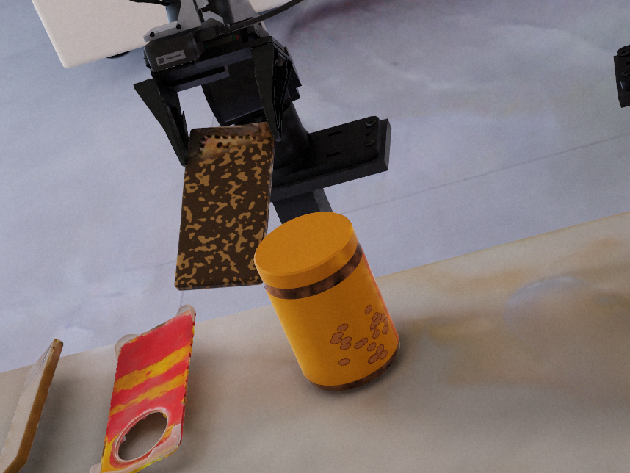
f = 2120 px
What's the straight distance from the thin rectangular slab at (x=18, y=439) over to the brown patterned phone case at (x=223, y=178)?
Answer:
The direct distance between the thin rectangular slab at (x=18, y=439) and the brown patterned phone case at (x=223, y=178) works out to 0.34m.
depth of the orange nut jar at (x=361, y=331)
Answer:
The distance between the lens and the orange nut jar at (x=361, y=331) is 1.53m.
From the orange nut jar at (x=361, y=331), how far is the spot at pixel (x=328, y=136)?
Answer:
The distance separating the orange nut jar at (x=361, y=331) and the spot at pixel (x=328, y=136) is roughly 0.58m.
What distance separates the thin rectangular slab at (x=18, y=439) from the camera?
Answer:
The distance from the camera to the thin rectangular slab at (x=18, y=439) is 1.60m.
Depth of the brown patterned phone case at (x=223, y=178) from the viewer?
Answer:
The brown patterned phone case at (x=223, y=178) is at a depth of 1.83m.
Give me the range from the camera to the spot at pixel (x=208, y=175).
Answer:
The spot at pixel (x=208, y=175) has a depth from the camera of 1.83m.
